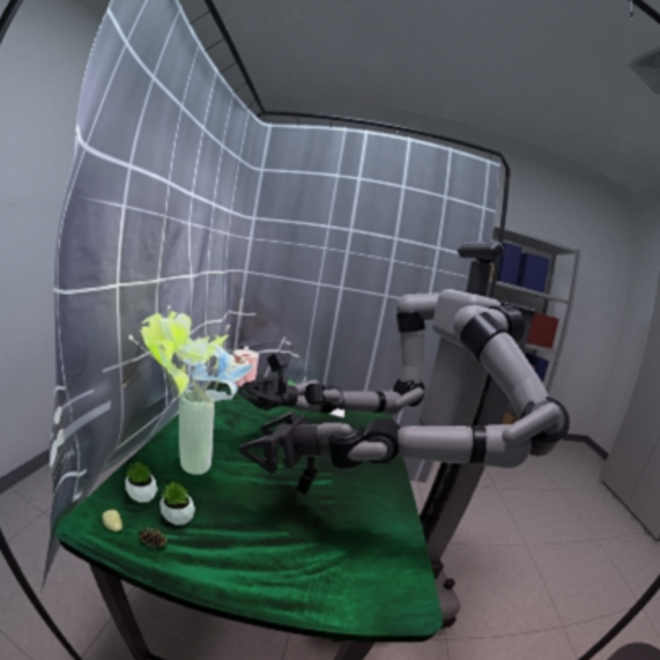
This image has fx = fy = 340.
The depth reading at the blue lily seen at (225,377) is 23.6 inches.
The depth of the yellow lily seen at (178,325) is 23.7 inches.
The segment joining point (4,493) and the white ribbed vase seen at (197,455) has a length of 56.7 inches.
